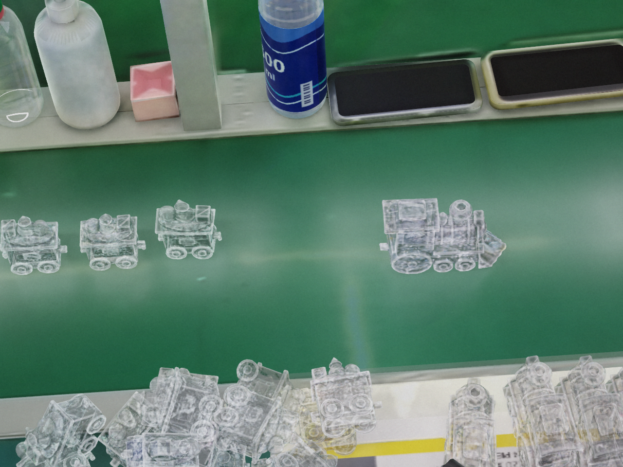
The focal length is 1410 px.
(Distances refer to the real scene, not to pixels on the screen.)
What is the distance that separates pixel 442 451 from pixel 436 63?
45.6 cm

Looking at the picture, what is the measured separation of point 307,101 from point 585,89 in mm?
298

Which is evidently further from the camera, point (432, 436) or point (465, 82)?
point (465, 82)

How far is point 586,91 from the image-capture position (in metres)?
1.501

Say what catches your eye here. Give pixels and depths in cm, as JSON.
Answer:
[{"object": "black phone", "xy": [381, 88], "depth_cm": 151.6}, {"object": "clear toy car", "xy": [103, 247], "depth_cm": 138.3}, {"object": "frosted white bottle", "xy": [93, 80], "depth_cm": 144.7}, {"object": "locomotive", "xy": [547, 416], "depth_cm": 120.7}]

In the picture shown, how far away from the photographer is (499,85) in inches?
59.40

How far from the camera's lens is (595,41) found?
1539 mm

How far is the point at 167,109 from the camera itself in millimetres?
1502

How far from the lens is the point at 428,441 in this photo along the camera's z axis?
1.292m

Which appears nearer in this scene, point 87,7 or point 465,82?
point 87,7

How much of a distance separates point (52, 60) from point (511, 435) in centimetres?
58.4

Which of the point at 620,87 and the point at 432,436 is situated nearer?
the point at 432,436

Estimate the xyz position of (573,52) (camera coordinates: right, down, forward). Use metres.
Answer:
(0.284, -0.196, 1.531)

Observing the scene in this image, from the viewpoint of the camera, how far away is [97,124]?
150.2 cm

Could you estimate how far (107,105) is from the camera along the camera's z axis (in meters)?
1.489

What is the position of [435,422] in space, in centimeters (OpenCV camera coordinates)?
(11.5, 17.4, 130.3)

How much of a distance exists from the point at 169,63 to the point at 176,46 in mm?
117

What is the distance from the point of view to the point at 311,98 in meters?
1.481
